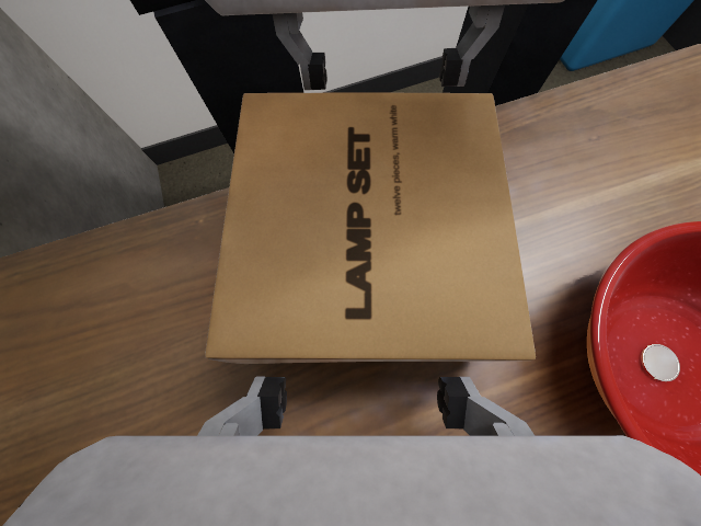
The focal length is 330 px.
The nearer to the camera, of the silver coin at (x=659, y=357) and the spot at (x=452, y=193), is the spot at (x=452, y=193).
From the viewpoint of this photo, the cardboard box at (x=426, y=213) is 16.9 centimetres away.
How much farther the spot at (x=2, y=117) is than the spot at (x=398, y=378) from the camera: 42.8 centimetres.
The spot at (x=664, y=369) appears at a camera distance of 22.0 centimetres.
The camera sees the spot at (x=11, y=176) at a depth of 63.0 centimetres.
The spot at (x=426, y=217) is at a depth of 16.8 centimetres.
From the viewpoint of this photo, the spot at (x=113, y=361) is 23.5 centimetres away.
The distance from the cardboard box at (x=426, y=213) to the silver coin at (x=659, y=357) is 20.0 centimetres.
